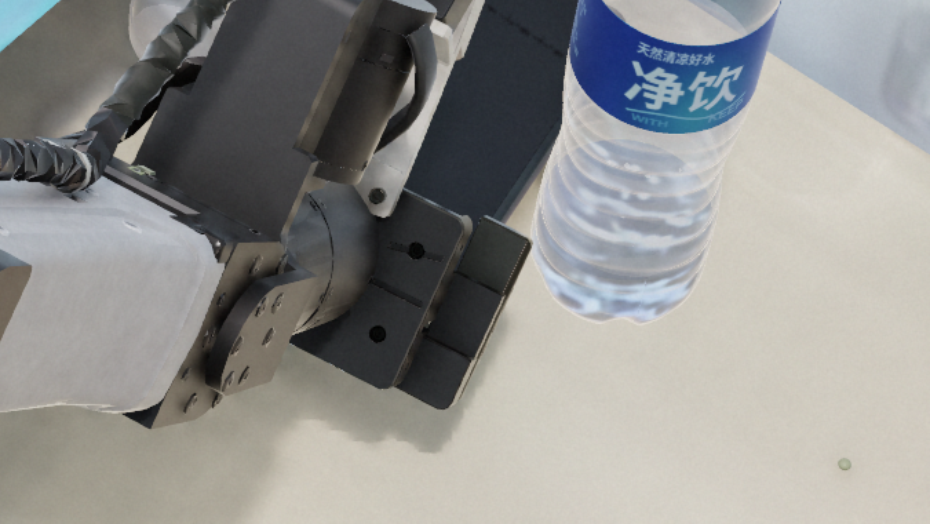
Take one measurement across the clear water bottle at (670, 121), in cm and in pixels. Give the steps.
Physical size: about 6.1 cm
Opposite edges: (563, 99), (738, 135)
Size in pixels = sqrt((738 - 563)^2 + (135 - 99)^2) = 179 px
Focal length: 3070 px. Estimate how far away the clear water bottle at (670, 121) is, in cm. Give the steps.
Distance = focal length * physical size / size in pixels = 3070 * 6.1 / 179 = 104.6 cm
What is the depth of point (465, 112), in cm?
116.3
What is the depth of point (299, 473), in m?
1.077
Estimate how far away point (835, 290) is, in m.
1.145
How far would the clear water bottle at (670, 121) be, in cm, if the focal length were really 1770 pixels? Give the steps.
Distance = focal length * physical size / size in pixels = 1770 * 6.1 / 179 = 60.3 cm
